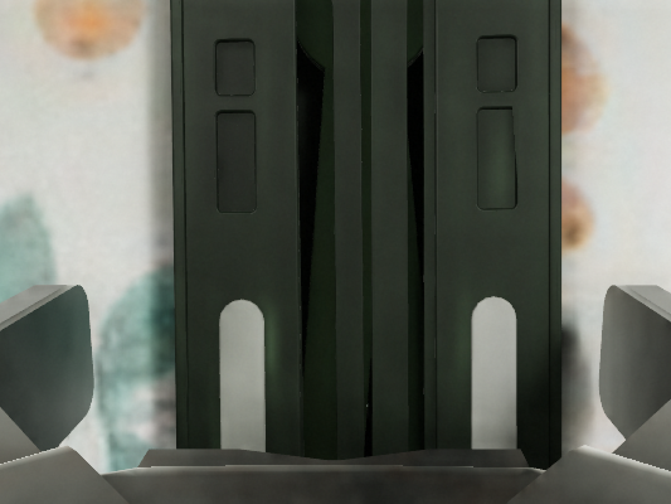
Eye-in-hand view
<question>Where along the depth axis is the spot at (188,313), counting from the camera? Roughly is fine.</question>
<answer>I'd say 12 cm.</answer>
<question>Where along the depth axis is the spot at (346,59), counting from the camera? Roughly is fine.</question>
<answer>I'd say 12 cm.</answer>
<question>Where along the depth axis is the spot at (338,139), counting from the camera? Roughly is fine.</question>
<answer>I'd say 12 cm.</answer>
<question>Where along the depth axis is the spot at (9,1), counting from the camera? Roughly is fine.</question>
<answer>I'd say 14 cm.</answer>
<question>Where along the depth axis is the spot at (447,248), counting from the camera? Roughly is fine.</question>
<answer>I'd say 12 cm.</answer>
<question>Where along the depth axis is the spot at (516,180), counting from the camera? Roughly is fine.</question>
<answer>I'd say 12 cm.</answer>
